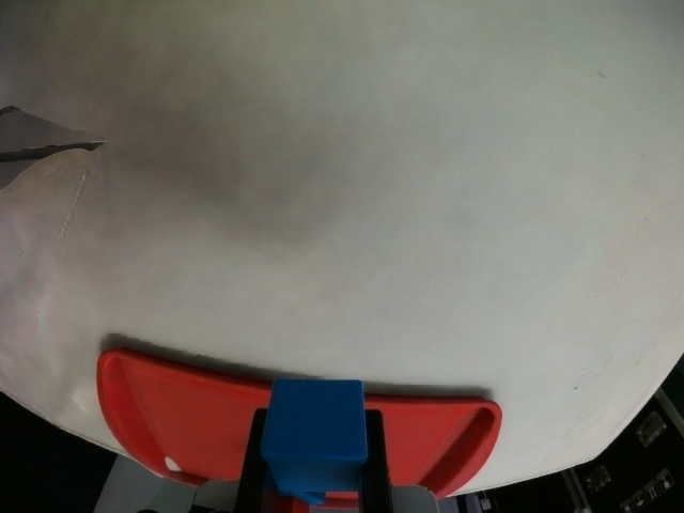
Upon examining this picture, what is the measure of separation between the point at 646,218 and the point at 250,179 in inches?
11.28

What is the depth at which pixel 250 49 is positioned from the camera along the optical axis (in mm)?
125

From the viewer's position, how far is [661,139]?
0.439 feet

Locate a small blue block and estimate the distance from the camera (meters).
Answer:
(317, 456), 0.071 meters

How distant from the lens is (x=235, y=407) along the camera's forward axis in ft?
0.771

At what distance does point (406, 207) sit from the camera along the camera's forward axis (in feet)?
0.534

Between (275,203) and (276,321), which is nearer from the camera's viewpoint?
(275,203)

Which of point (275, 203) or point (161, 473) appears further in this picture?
point (161, 473)

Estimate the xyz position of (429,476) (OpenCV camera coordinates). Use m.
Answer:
(0.103, 0.260, 0.299)

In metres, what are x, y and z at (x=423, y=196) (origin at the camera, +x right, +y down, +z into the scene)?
(0.043, -0.032, 0.160)

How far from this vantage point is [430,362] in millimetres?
215

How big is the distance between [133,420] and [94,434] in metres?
0.175

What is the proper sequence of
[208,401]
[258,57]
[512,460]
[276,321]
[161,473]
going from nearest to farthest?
[258,57]
[276,321]
[208,401]
[161,473]
[512,460]

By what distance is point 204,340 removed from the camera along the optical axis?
20.5 cm

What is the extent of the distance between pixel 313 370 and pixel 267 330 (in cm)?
4.7

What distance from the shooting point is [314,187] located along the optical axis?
15.8 centimetres

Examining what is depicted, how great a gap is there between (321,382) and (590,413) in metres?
0.410

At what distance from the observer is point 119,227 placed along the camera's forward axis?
0.164 meters
